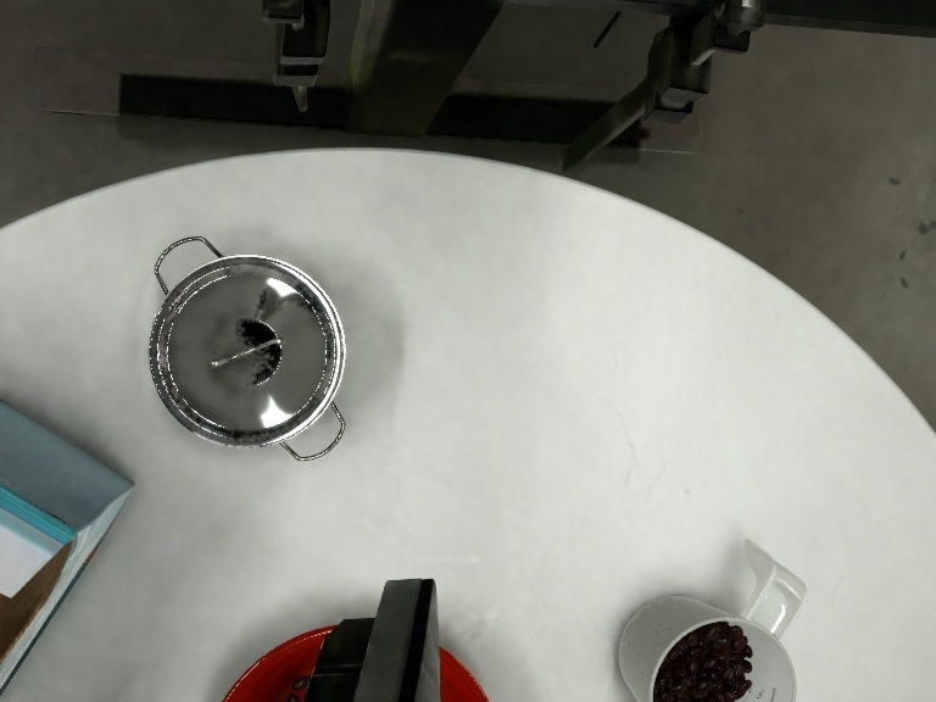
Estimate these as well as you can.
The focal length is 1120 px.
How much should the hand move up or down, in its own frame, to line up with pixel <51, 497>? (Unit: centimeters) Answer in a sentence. The TCP, moving up or down in gripper coordinates to center on pixel <51, 497>, needs to go 11 cm down.
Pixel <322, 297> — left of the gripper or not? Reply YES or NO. YES
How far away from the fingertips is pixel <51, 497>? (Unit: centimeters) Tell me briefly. Straight-line range from the fingertips to pixel <51, 497>: 41 cm.
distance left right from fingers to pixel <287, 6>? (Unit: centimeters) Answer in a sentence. The left/right displacement of pixel <287, 6> relative to the tool tip is 13 cm to the left.
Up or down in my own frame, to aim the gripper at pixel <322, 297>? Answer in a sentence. In the gripper frame, the vertical direction toward pixel <322, 297> is down.
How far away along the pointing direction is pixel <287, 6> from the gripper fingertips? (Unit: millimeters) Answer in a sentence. Depth-wise, along the approach, pixel <287, 6> lies in front of the fingers by 340 mm.
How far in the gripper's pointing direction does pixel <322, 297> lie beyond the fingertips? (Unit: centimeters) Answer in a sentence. The approach-axis offset between the TCP and pixel <322, 297> is 42 cm.
